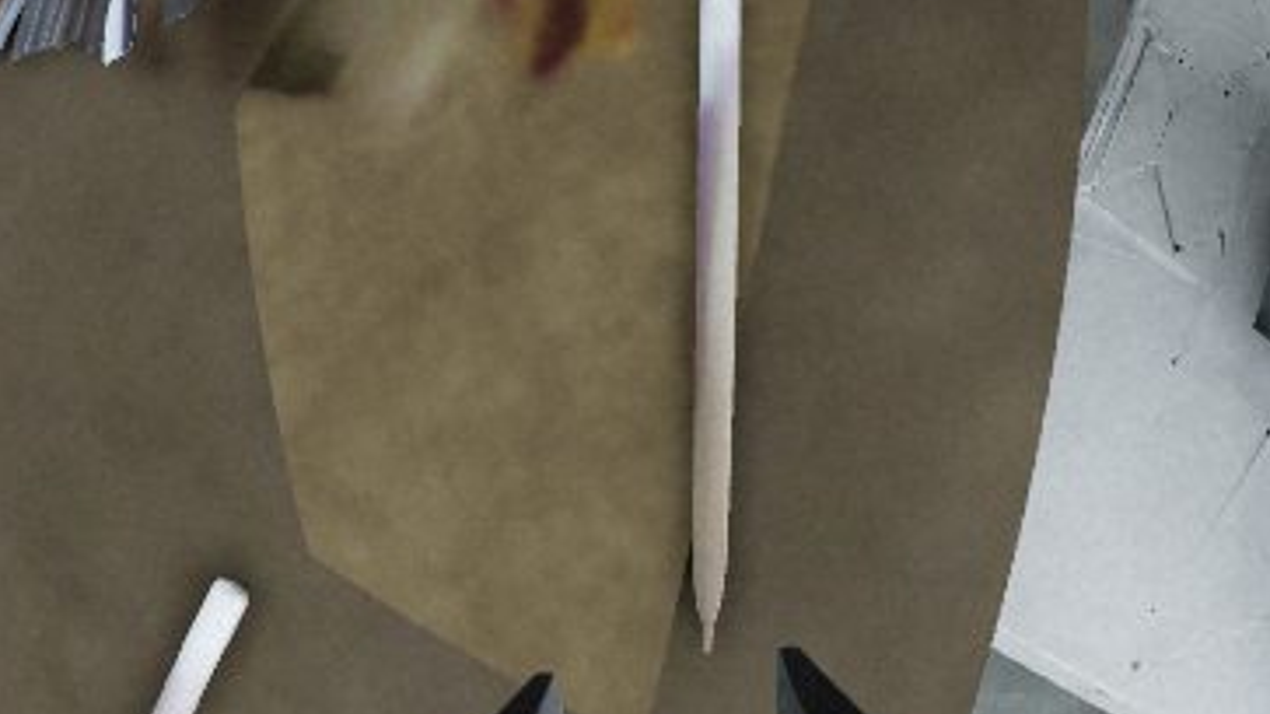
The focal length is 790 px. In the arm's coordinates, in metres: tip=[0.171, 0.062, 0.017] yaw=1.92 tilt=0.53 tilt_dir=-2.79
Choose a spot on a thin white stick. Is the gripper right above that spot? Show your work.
Thin white stick: pixel (711, 439)
Going straight down, the gripper lands at: (678, 607)
Gap right in the picture ≈ 0.012 m
Gap up in the picture ≈ 0.044 m
Picture right, in the arm's axes = (cos(yaw), sin(yaw)) = (cos(1.92), sin(1.92)) = (-0.342, 0.940)
Picture up, in the arm's axes = (-sin(yaw), cos(yaw)) = (-0.940, -0.342)
Move = gap right * picture right + gap up * picture up = 0.012 * (-0.342, 0.940) + 0.044 * (-0.940, -0.342) = (-0.045, -0.004) m
Goal = tip + move = (0.171, 0.062) + (-0.045, -0.004) = (0.126, 0.058) m
Distance to move = sqrt((-0.045)^2 + (-0.004)^2) = 0.045 m
Lined up (within 0.02 m)? 0.045 >= 0.02, so no
